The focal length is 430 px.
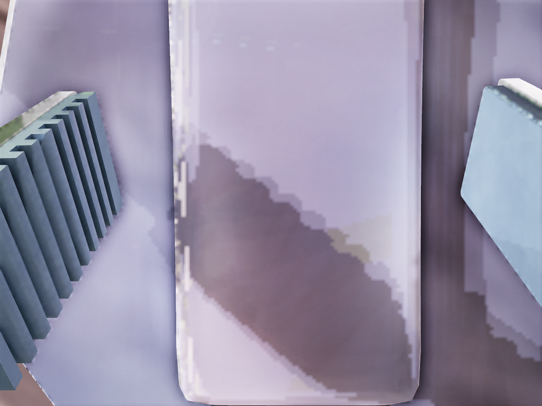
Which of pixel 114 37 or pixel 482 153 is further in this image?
pixel 114 37

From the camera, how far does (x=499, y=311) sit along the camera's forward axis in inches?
3.99

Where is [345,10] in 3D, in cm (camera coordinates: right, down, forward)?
(1.5, -3.8, 8.6)

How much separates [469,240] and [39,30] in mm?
111

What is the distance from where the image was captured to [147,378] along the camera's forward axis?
104mm

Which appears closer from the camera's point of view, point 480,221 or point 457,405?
point 480,221

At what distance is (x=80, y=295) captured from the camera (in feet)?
0.34

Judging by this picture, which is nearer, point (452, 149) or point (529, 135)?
point (529, 135)

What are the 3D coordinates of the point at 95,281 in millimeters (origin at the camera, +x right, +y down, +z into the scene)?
(-42, 19, 103)

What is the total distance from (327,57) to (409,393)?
2.80 inches

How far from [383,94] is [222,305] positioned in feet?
0.18

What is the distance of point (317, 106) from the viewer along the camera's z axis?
88 mm

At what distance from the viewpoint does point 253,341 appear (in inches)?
3.56

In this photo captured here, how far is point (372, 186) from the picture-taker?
89mm

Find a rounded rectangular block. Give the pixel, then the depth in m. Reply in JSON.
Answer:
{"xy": [315, 127], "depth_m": 0.089}

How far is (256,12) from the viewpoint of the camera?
0.09 metres

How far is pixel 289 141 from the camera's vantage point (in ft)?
0.29

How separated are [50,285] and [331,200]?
0.05 m
